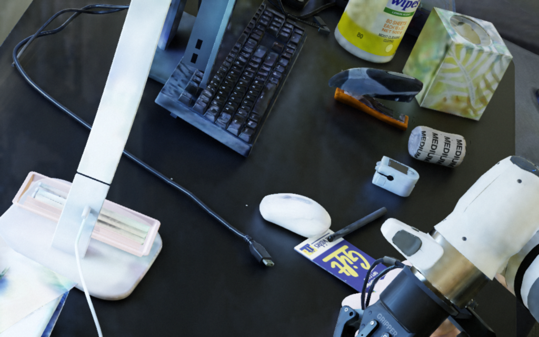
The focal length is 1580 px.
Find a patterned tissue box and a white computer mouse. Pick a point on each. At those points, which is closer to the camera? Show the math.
Patterned tissue box: pixel (458, 63), depth ≈ 254.8 cm
White computer mouse: pixel (293, 211), depth ≈ 209.4 cm
Comparison: 209.4 < 254.8
Answer: white computer mouse
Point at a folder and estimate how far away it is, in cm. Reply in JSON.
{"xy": [30, 329], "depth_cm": 165.0}
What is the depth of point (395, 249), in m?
2.178
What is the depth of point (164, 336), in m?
1.817
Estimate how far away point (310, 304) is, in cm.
198.6
